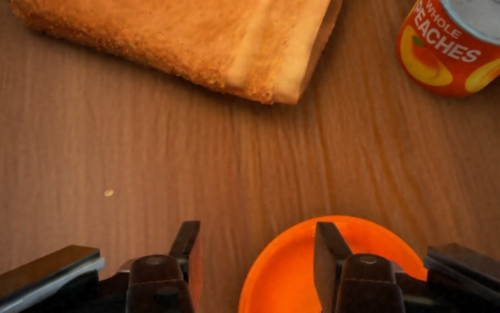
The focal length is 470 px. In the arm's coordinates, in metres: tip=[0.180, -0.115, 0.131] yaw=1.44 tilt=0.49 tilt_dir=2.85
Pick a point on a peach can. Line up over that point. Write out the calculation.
Peach can: pixel (419, 37)
Where the gripper would land: (242, 272)
Offset right in the image ≈ 0.094 m
Offset up in the image ≈ 0.125 m
Image right, in the arm's axes = (cos(yaw), sin(yaw)) = (cos(1.44), sin(1.44)) = (0.130, 0.991)
Image up, in the arm's axes = (-sin(yaw), cos(yaw)) = (-0.991, 0.130)
Move = offset right · image right + offset up · image up = 0.094 · (0.130, 0.991) + 0.125 · (-0.991, 0.130) = (-0.112, 0.109) m
Target = tip + move = (0.180, -0.115) + (-0.112, 0.109) = (0.068, -0.006) m
Distance to move = √((-0.112)² + 0.109²) = 0.156 m
Lined up before moving (within 0.02 m)? 0.156 ≥ 0.02, so no
